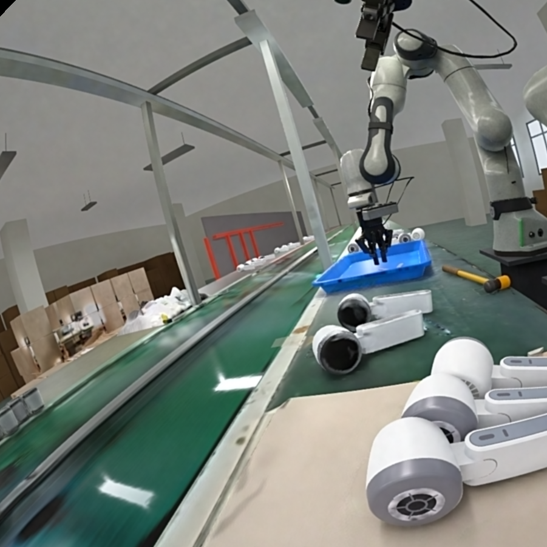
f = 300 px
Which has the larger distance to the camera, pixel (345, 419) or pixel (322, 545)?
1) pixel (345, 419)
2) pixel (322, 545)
1) pixel (345, 419)
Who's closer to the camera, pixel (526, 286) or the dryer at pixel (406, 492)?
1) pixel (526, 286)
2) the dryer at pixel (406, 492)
2) the dryer at pixel (406, 492)
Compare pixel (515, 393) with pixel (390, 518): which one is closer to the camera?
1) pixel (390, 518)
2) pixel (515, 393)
1) pixel (390, 518)
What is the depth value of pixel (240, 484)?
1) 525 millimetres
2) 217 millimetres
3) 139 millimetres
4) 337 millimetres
2) 217 millimetres
